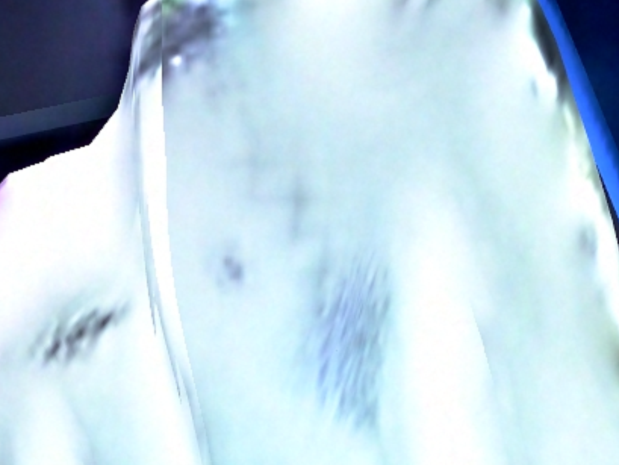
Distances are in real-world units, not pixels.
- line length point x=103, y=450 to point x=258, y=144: 4.5 cm
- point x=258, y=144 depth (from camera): 46.6 cm
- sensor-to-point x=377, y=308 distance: 43.6 cm
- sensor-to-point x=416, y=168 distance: 44.0 cm
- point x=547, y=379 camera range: 41.8 cm
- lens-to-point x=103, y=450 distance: 46.0 cm
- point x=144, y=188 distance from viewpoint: 46.7 cm
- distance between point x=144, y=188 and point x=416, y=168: 4.4 cm
